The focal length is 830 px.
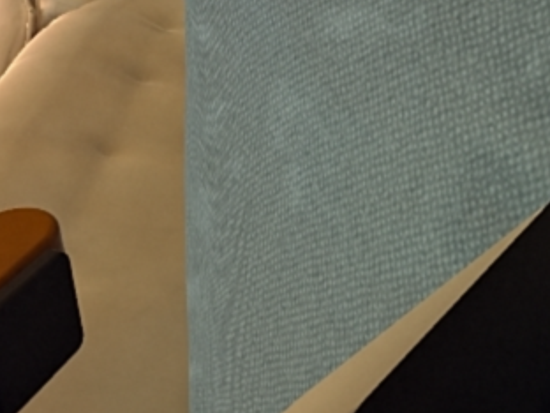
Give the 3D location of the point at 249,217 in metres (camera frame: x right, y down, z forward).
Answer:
(-0.009, 0.004, 0.300)

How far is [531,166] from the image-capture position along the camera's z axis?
19.2 centimetres

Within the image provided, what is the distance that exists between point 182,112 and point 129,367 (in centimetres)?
41.4

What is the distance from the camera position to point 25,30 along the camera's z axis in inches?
43.30

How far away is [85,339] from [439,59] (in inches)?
14.95

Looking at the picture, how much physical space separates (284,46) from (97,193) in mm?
451

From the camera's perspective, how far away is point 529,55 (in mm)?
190

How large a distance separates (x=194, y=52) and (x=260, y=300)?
0.364 ft

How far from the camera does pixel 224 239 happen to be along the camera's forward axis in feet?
1.058

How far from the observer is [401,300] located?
231mm

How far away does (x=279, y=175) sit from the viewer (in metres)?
0.280

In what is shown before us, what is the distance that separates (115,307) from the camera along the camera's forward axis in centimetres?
57.4

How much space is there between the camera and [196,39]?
335mm

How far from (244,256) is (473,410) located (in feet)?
0.907

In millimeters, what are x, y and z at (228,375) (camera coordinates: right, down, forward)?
(-17, 62, 318)

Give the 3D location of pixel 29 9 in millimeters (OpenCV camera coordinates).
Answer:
(-325, -260, 1088)

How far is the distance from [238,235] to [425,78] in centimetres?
11.2

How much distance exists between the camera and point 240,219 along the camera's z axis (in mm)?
307
